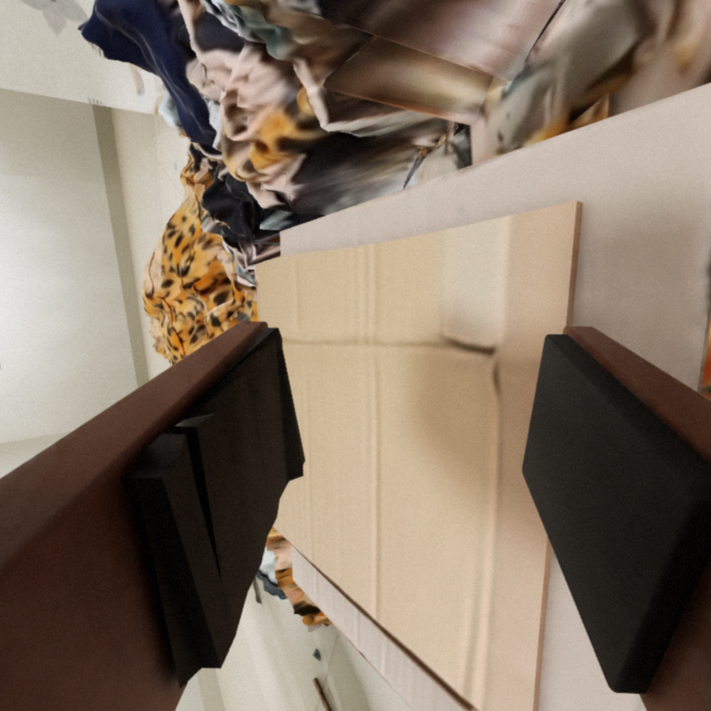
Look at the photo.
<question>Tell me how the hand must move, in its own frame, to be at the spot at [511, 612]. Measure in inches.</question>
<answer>right by 1.4 in, then down by 3.9 in, then forward by 1.4 in</answer>
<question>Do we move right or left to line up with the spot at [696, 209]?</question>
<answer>right</answer>
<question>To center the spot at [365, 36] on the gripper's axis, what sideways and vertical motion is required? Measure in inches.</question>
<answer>left by 0.8 in, then up by 3.5 in</answer>
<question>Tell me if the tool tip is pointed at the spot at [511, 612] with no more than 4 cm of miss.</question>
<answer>no</answer>
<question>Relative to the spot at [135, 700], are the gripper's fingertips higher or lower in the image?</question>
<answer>higher</answer>
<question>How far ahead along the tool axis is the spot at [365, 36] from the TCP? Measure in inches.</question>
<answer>6.4 in</answer>
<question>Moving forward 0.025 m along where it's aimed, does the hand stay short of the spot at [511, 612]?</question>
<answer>yes</answer>
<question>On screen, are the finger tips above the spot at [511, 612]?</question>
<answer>yes</answer>
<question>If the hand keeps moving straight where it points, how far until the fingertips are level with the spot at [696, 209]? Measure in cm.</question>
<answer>4.4 cm</answer>
